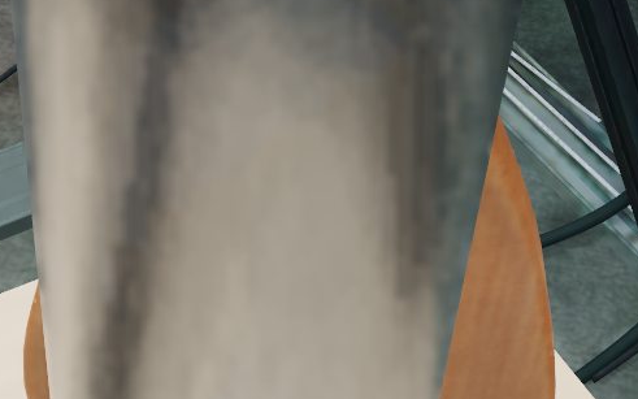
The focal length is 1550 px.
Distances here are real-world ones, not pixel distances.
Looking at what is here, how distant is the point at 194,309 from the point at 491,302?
14.0 cm

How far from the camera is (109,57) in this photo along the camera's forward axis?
0.202ft

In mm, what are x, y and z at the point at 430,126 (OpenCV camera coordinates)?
(5, -3, 64)

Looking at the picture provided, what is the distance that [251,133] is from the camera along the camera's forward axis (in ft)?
0.20

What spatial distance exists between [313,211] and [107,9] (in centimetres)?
1.3

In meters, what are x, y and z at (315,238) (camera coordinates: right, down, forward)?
(0.000, 0.002, 0.067)

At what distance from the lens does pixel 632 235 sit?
136.7cm

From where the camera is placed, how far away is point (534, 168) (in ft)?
4.71

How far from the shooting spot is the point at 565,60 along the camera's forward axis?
1543 millimetres

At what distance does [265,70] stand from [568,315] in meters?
1.29

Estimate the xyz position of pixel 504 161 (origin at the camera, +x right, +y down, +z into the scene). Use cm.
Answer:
(2.3, -0.5, 18.9)

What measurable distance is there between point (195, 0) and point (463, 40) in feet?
0.04

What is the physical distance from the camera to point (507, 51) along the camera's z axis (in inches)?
2.53

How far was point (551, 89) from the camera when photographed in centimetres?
148.6

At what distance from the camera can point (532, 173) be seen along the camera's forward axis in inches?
56.54

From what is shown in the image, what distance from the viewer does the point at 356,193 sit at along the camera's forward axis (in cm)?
6.6
